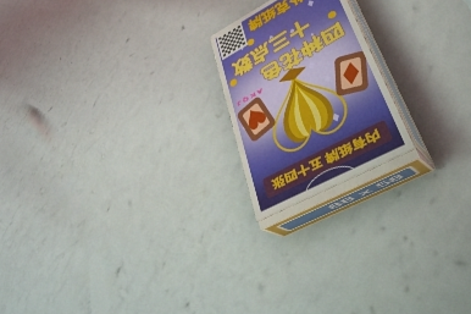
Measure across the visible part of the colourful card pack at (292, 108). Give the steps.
Real size ≈ 5.9 cm
Edges: (235, 135), (386, 65)
Size in the image = √((386 - 235)² + (135 - 65)²) = 166 px
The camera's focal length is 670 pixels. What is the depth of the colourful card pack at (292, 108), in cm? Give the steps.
Depth = focal length · real size / size in the image = 670 · 5.9 / 166 = 23.8 cm
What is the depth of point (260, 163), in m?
0.23
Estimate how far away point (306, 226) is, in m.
0.23
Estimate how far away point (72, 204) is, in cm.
31.4
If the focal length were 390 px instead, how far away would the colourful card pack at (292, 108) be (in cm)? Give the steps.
Depth = focal length · real size / size in the image = 390 · 5.9 / 166 = 13.9 cm
